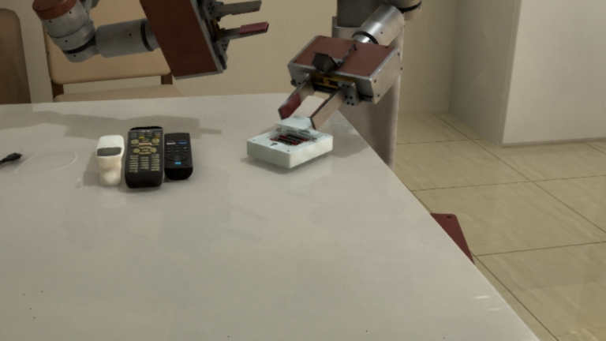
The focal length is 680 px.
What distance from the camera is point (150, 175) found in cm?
85.7

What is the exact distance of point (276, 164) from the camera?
943mm

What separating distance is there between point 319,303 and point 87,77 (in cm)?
191.5

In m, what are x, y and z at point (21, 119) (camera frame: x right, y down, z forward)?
(-0.461, -0.083, 1.113)

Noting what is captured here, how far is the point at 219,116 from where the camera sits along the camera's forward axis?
3.762 ft

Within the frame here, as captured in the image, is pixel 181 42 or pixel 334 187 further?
pixel 181 42

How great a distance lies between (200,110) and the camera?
1.178 m

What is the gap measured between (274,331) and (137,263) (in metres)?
0.183

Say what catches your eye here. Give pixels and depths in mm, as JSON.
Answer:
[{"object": "large black remote", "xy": [151, 151], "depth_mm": 925}, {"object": "white battery cover", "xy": [295, 119], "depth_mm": 983}, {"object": "white thermometer", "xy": [108, 166], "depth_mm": 870}, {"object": "small black remote", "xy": [176, 141], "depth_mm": 974}]

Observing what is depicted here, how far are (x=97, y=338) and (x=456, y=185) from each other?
7.922 feet

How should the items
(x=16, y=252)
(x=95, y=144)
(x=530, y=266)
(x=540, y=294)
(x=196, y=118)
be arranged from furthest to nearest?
(x=530, y=266) > (x=540, y=294) > (x=196, y=118) > (x=95, y=144) > (x=16, y=252)

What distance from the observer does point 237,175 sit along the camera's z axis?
90.8cm

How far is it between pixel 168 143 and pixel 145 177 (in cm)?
12.2

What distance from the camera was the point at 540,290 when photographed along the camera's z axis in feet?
6.873

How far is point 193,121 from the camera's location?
3.664ft

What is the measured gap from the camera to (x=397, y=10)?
3.544 ft

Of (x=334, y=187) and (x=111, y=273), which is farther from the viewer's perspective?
(x=334, y=187)

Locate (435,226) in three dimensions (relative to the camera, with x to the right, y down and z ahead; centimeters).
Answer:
(15.2, 6.4, 77.9)
